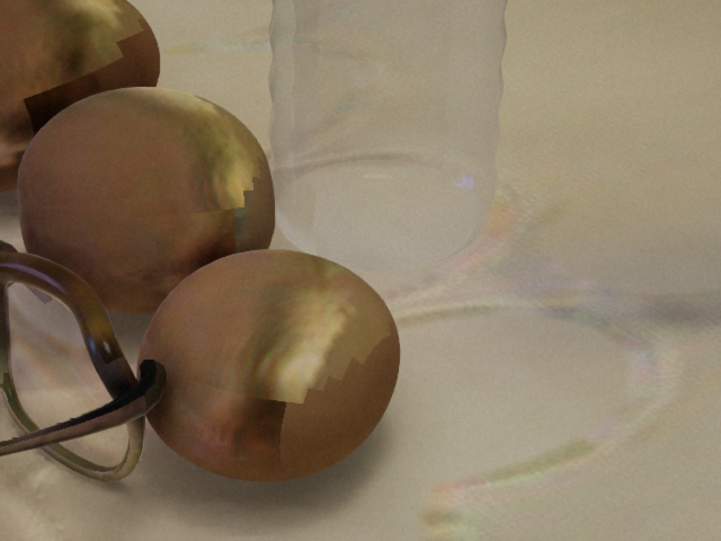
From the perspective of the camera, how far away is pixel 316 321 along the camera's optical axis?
548 millimetres

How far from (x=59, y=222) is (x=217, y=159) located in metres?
0.038

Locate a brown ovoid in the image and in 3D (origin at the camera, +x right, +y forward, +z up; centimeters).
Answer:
(266, 380), at (-1.9, 54.0, -2.2)

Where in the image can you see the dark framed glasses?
[73,431]

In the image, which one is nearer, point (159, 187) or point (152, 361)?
point (152, 361)

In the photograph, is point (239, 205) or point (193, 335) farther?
point (239, 205)

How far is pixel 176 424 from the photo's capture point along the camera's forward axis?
54.6cm

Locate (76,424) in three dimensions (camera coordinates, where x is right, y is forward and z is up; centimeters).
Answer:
(-5.7, 52.8, -3.1)

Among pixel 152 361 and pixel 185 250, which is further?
pixel 185 250

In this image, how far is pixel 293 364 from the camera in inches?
21.33

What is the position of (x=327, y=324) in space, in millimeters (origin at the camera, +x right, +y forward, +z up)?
(-7, 549, -11)

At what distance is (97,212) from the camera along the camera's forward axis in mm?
588

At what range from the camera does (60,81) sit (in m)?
0.640

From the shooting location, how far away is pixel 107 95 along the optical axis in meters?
0.612

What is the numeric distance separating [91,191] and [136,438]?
2.59 inches

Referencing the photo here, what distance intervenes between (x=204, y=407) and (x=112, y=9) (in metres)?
0.155

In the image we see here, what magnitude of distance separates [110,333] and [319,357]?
0.141 feet

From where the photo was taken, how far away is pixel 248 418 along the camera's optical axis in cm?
54.0

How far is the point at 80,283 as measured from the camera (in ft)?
1.824
